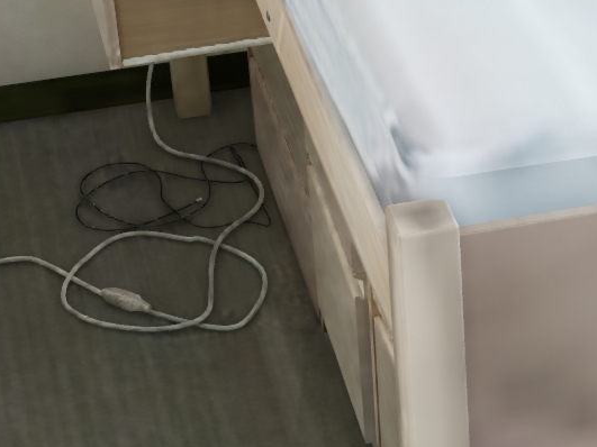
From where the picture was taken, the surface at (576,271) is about 2.7 m away.
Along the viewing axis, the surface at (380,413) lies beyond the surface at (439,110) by 1.1 m.
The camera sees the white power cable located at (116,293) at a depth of 4.4 m.
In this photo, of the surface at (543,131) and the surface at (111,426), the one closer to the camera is the surface at (543,131).
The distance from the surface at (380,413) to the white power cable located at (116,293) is 0.7 m.
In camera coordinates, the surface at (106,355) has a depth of 4.2 m.
